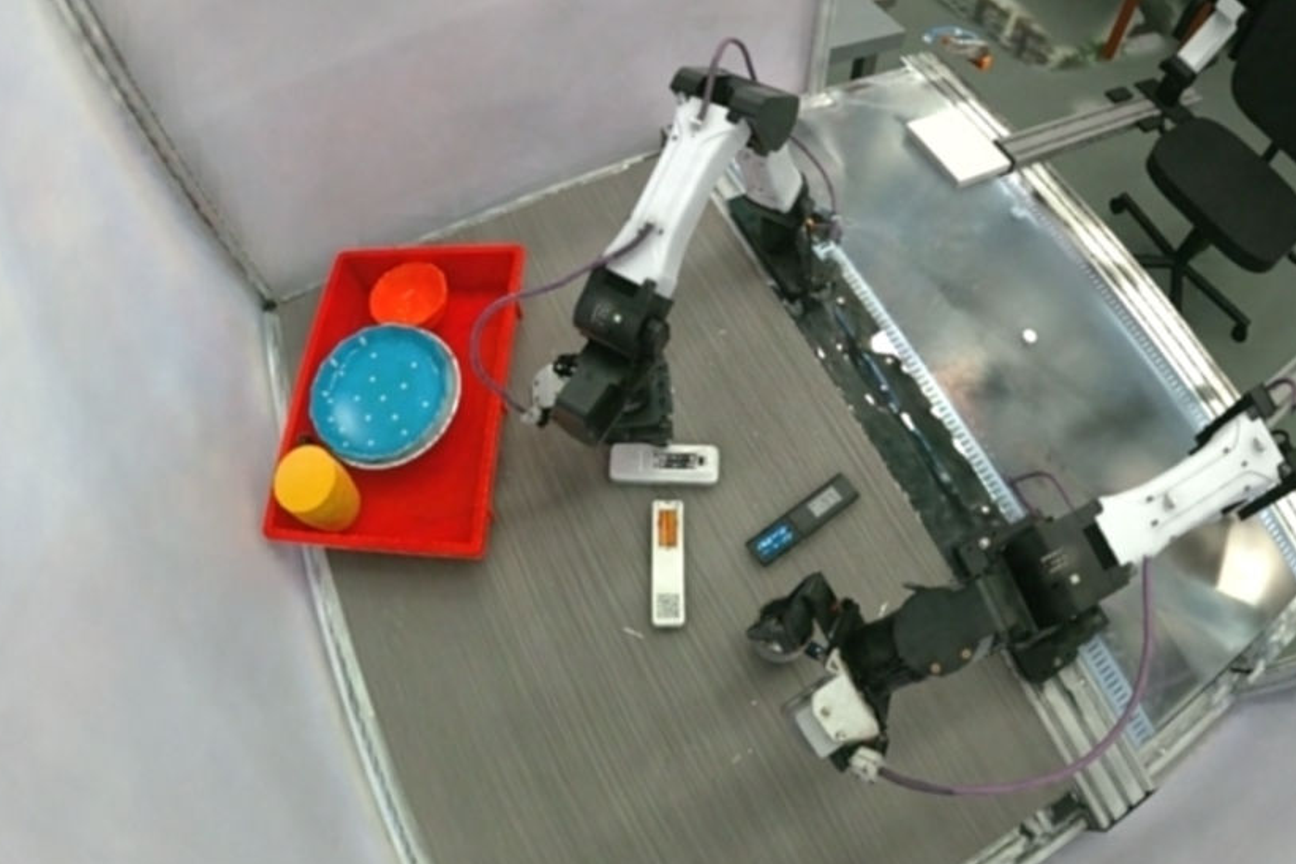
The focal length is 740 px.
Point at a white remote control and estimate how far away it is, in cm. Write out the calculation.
Location: (644, 468)
Edges: (610, 463), (718, 465)
Size in pixels = sqrt((718 - 610)^2 + (465 - 463)^2) = 108 px
Actual size: about 13.3 cm
Depth = focal length * actual size / size in pixels = 740 * 13.3 / 108 = 91.1 cm
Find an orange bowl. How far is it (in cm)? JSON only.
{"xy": [422, 297], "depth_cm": 102.8}
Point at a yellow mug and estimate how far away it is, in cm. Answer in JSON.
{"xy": [337, 515], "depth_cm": 81.4}
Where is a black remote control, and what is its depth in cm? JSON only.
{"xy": [825, 510], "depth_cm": 87.5}
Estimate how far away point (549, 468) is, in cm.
91.3
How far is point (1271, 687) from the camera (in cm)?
68.9
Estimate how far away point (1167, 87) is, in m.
1.25
